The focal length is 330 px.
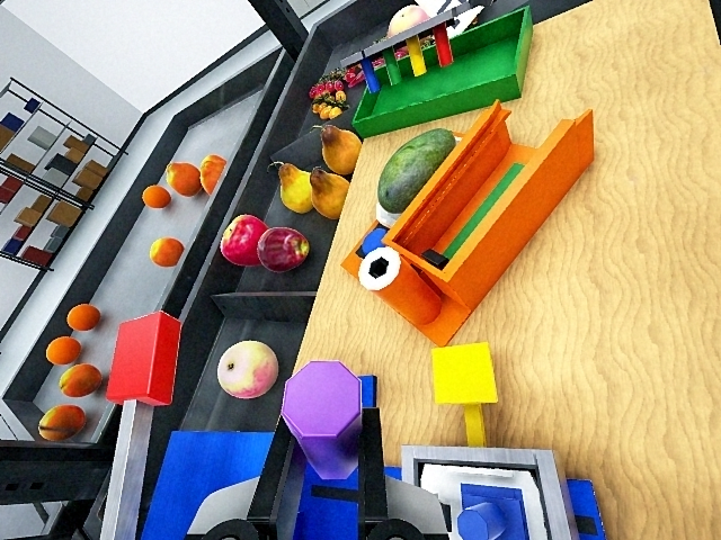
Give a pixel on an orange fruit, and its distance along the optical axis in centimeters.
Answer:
(91, 378), 76.2 centimeters

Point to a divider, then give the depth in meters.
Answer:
[275,302], 0.503 meters

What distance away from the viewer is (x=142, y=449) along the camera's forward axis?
0.500ft

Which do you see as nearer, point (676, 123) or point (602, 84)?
point (676, 123)

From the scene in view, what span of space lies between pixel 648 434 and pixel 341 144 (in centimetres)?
52.1

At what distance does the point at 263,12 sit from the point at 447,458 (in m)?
1.052

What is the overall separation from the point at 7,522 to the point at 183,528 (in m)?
1.005

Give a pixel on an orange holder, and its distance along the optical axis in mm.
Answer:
(475, 213), 309 mm

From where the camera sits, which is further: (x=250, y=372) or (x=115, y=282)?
(x=115, y=282)

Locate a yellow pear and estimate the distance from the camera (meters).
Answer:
(302,204), 0.597 meters

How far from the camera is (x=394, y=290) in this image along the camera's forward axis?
0.764ft

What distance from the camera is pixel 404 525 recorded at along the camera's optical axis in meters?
0.065

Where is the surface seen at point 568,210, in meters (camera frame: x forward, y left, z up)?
(0.266, -0.170, 0.048)

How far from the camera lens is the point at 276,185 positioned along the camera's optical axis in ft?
2.428

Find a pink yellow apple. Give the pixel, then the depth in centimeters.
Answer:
(240,362), 43.5 centimeters

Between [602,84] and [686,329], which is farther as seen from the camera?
[602,84]

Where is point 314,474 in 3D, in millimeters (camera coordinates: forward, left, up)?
(278, 39, -174)

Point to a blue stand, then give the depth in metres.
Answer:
(568,519), 0.155 metres

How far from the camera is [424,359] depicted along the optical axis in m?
0.278

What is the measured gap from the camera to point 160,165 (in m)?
1.303

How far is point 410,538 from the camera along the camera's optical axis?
6.3cm

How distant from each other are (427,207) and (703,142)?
0.653 ft

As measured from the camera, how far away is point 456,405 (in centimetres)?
24.8
